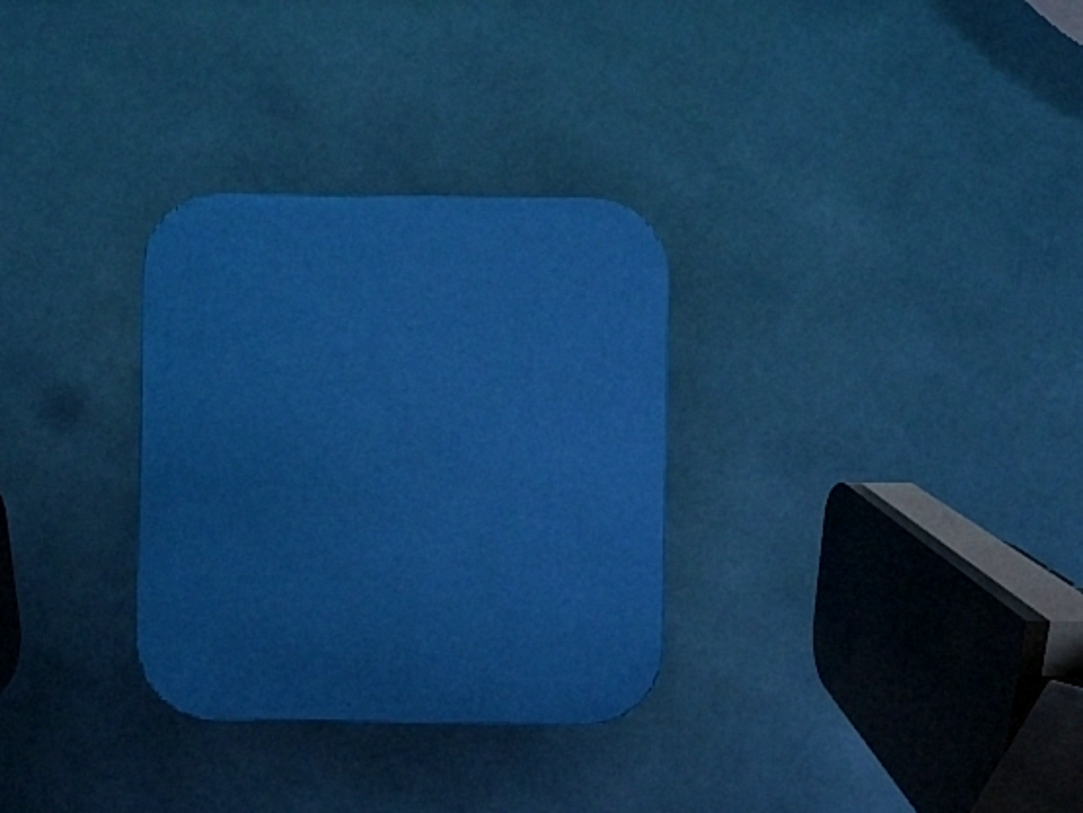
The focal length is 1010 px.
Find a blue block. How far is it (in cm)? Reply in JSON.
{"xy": [454, 522], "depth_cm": 11.7}
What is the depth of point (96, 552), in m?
0.17
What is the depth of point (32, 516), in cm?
17.2
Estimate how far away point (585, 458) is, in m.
0.12
